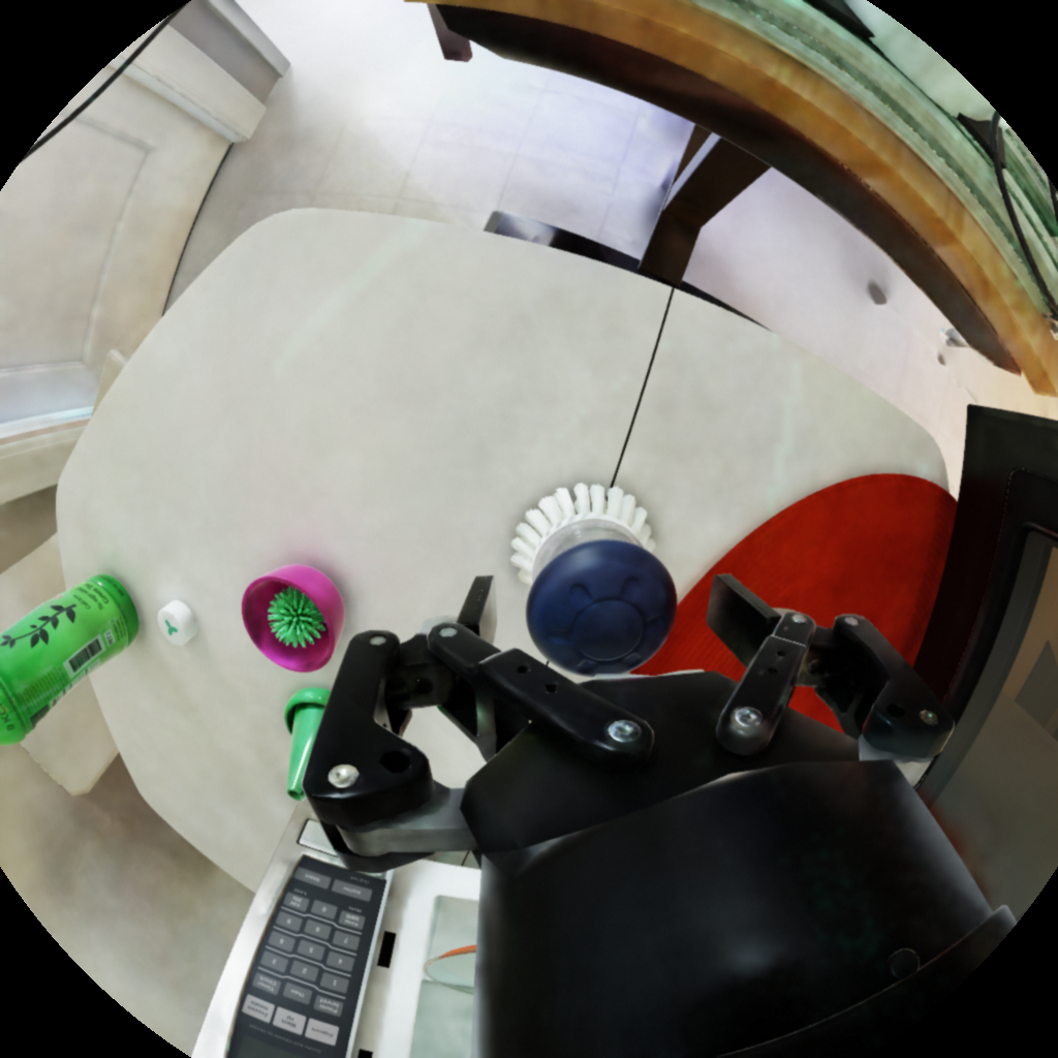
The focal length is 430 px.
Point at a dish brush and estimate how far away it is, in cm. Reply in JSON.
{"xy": [582, 614], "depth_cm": 14.6}
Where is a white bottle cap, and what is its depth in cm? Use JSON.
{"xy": [181, 628], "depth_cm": 22.9}
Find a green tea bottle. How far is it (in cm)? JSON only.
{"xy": [105, 626], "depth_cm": 20.5}
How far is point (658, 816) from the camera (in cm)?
3.7
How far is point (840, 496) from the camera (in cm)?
20.9
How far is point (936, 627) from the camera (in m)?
0.21
